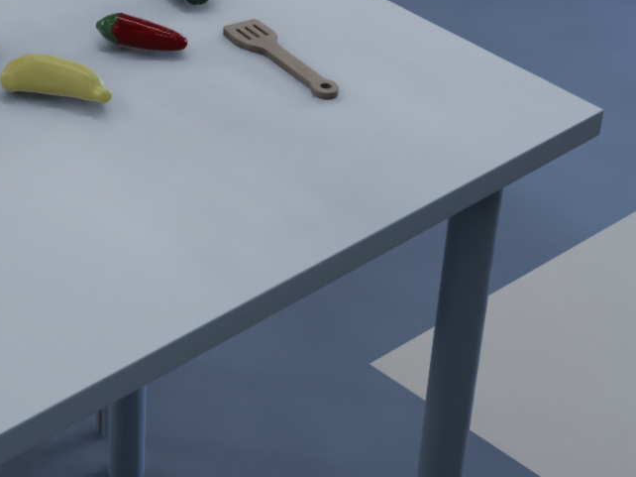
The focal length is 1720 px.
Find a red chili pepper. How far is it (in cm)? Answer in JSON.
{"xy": [116, 28], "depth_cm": 146.9}
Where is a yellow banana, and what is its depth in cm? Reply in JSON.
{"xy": [27, 75], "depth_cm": 138.6}
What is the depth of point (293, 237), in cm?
123.8
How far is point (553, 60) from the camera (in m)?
3.132
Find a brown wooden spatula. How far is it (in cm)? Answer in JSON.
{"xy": [245, 31], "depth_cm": 151.1}
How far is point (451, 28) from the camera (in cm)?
322.9
